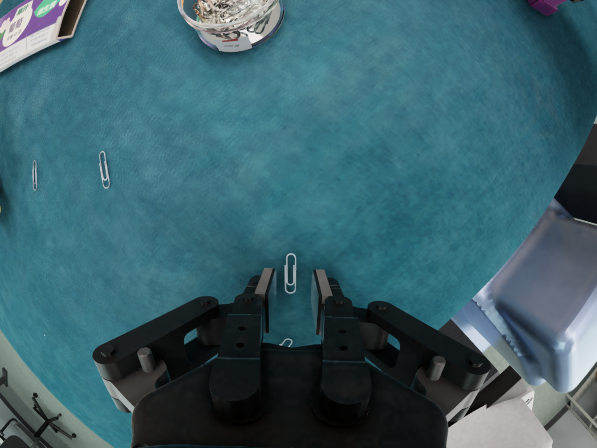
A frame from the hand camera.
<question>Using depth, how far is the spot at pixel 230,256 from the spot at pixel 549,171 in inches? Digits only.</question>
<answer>10.6</answer>
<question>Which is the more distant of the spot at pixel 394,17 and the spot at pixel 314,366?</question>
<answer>spot at pixel 394,17</answer>
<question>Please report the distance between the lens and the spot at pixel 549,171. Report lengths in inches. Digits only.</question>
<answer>5.9</answer>
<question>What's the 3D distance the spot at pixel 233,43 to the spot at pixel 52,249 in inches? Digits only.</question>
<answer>9.1</answer>
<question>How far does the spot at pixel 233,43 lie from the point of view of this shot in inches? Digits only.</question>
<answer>4.9</answer>
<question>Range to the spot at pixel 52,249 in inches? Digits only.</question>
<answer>6.5</answer>
